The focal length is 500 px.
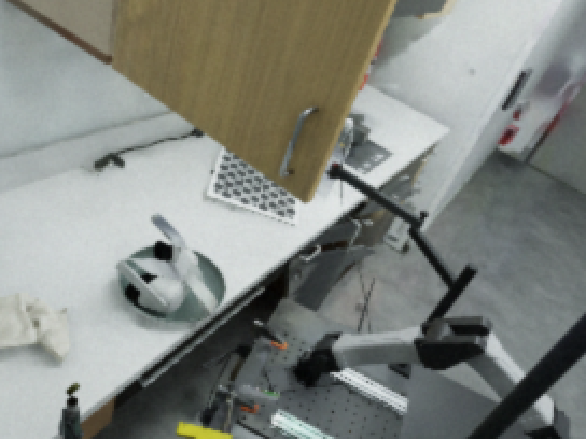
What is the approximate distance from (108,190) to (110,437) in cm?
91.3

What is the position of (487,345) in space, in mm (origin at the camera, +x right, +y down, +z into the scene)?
(353, 230, 925)

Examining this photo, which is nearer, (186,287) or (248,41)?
(248,41)

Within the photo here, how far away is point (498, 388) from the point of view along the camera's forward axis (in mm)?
943

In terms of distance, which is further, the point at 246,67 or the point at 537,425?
the point at 537,425

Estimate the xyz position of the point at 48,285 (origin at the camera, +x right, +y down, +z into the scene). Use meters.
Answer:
(-0.542, 0.145, 1.087)

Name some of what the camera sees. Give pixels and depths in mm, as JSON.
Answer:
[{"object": "crumpled cloth", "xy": [26, 330], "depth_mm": 944}, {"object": "headset", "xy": [162, 295], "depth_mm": 1074}]

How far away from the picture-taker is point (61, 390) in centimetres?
91.1

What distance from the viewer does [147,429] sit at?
1.792 metres

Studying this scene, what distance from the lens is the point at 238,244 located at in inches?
55.42

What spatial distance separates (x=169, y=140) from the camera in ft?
5.654

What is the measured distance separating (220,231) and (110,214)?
0.302 metres

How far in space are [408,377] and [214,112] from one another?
902 mm

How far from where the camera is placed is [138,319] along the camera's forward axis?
1.094 m

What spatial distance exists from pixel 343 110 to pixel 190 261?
2.010 feet

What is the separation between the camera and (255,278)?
1.320m

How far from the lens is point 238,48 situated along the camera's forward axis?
722 millimetres

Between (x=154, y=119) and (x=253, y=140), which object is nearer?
(x=253, y=140)
